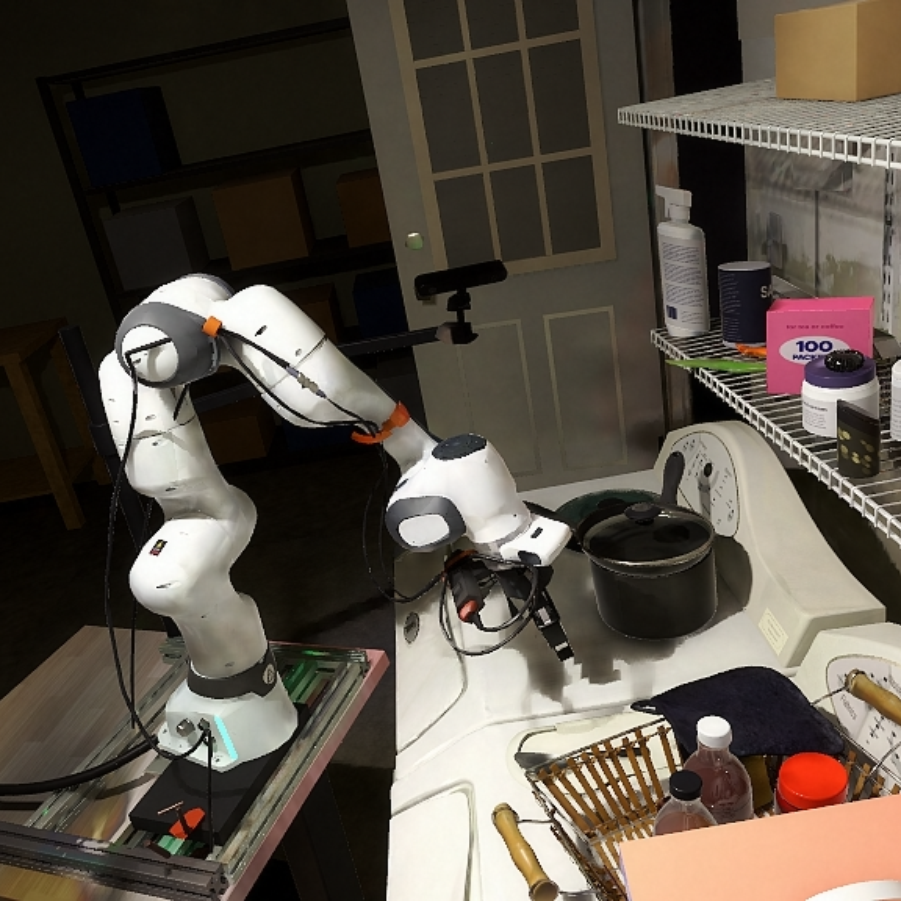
Guess the length of the glass lid at (x=689, y=535). A rough figure will do. Answer in a sentence. Answer: Physically, the glass lid at (x=689, y=535) is about 0.2 m in length.
What is the direct line distance between the black pot at (x=624, y=607) and the wooden basket at (x=520, y=843)? A rough figure will do. Reply in plain English. Answer: Straight-line distance, the black pot at (x=624, y=607) to the wooden basket at (x=520, y=843): 0.5 m.
If you stretched a string from the white appliance at (x=429, y=876) straight to the glass lid at (x=689, y=535), how long would it be? A rough figure will do. Answer in a sentence. Answer: From the white appliance at (x=429, y=876) to the glass lid at (x=689, y=535) it is 0.6 m.
Tell me the distance from the viewpoint to the black pot at (x=624, y=607). A rough figure will do. Answer in a sentence. Answer: The scene depth at the black pot at (x=624, y=607) is 1.3 m.
